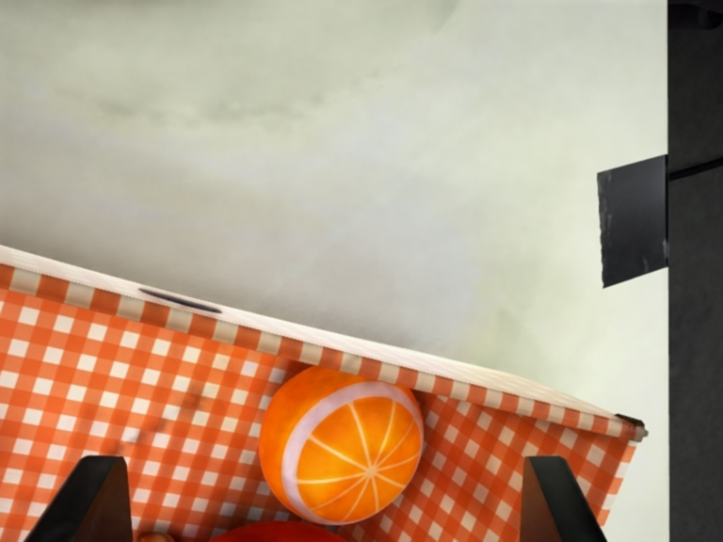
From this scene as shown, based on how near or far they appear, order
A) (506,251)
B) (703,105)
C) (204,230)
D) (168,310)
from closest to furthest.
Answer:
(168,310), (204,230), (506,251), (703,105)

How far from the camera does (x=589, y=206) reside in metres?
0.329

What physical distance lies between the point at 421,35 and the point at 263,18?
0.056m

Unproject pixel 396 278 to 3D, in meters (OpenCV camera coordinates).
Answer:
(0.013, 0.003, 0.305)

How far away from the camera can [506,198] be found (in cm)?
31.4

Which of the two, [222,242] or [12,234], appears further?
[222,242]

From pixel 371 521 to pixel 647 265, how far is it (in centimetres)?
15.8

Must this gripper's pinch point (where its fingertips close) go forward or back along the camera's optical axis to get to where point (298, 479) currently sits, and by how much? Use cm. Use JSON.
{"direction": "forward", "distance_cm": 11.2}

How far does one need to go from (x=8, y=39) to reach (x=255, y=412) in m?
0.144

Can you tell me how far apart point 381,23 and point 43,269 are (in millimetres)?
153

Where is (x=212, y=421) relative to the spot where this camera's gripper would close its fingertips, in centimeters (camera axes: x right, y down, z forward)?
(-4.6, 1.4, 14.0)

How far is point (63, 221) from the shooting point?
25.6cm

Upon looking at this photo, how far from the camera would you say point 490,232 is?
0.315 metres

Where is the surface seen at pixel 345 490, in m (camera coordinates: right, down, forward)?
(-0.005, 0.070, 0.261)

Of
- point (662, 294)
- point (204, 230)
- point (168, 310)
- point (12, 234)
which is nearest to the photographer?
point (168, 310)

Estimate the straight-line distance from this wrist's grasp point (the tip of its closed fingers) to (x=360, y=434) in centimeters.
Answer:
11.4

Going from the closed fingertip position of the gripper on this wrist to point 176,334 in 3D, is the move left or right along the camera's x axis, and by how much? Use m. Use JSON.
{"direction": "left", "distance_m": 0.055}

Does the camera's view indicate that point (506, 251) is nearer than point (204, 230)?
No

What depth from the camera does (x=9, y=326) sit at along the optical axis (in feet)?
0.825

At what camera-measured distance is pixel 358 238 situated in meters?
0.295

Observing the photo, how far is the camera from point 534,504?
12.8 cm

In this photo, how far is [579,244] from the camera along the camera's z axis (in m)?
0.332

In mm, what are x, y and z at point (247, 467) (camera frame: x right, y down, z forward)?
(-41, 71, 294)

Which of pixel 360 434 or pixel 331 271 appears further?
pixel 331 271

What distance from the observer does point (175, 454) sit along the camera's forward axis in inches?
11.14

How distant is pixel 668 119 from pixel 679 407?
528 mm

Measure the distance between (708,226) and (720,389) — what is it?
0.323m
